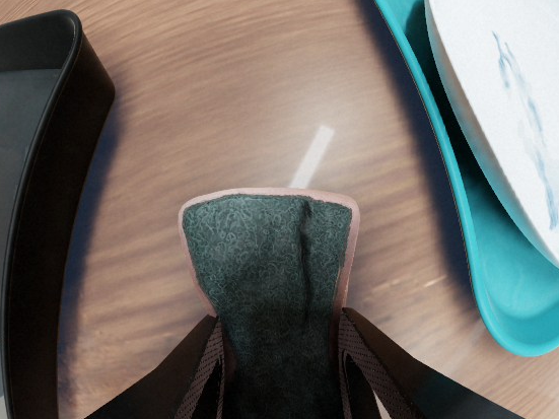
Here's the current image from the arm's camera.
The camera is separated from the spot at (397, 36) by 3.6 inches.
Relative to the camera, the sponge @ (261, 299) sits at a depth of 2.9 inches.
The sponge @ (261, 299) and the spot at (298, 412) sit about 1.5 inches from each other.
